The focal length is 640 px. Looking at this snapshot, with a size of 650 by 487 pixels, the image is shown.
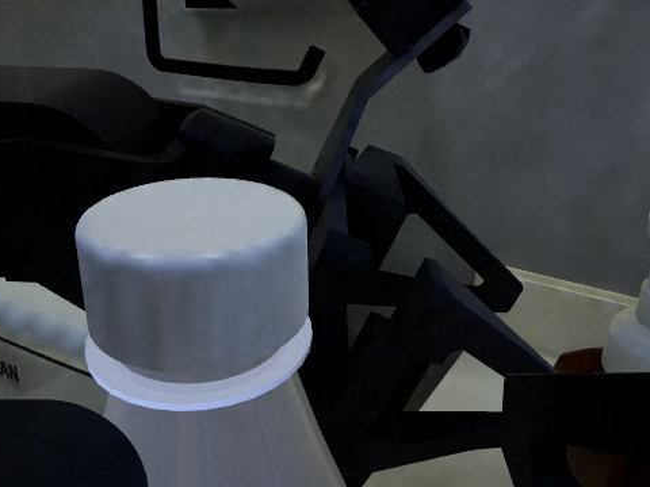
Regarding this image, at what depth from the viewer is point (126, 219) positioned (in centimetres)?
8.1

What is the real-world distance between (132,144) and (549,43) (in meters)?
0.27

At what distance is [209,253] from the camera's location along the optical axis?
0.238 ft

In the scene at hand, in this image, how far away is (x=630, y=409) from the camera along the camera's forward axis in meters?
0.07

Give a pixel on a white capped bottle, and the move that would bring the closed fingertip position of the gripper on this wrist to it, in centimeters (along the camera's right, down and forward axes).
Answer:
(228,242), offset (0.3, -3.0, -4.2)

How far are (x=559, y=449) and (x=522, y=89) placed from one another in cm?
32.0

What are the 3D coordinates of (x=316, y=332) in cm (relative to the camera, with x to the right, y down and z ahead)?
(-0.3, 3.0, 21.5)

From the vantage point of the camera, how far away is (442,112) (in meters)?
0.42

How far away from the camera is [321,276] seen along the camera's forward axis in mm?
173

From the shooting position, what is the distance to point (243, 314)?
76 mm

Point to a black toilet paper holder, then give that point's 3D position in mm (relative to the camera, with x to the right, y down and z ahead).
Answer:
[229,73], at (-66, -117, 441)

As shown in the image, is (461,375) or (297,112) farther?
(297,112)

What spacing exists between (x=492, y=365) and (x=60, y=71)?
17.3cm

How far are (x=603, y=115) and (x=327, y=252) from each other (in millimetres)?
265

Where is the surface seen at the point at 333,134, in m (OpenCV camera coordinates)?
(0.003, -0.036, 0.214)

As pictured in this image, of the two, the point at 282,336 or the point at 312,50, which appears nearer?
the point at 282,336

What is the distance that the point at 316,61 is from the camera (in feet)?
1.32

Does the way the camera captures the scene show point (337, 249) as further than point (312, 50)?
No

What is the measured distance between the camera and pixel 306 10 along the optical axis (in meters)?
0.44
